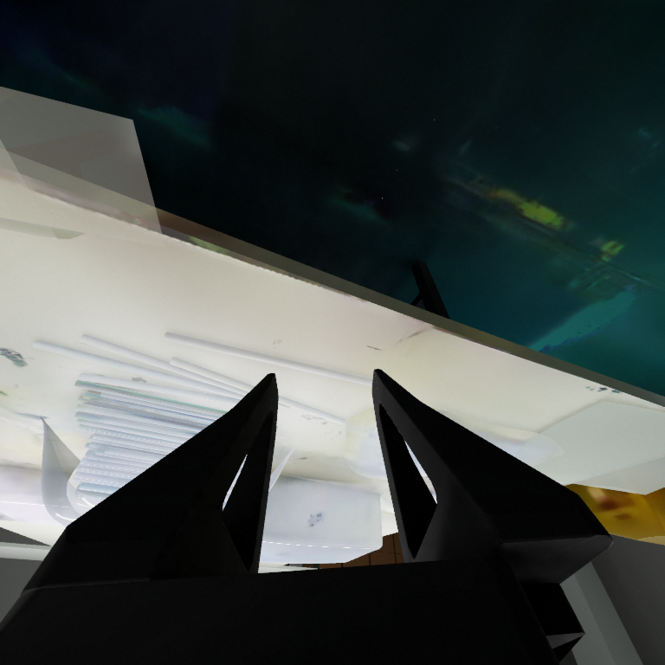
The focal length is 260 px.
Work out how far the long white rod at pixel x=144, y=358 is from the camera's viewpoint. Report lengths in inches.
10.0 in
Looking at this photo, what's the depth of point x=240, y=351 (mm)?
243 mm
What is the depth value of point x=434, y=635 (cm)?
3.2 cm
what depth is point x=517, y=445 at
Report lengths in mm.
349 mm
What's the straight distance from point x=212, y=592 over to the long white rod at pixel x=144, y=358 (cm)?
27.5 cm
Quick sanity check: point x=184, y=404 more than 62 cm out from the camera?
no
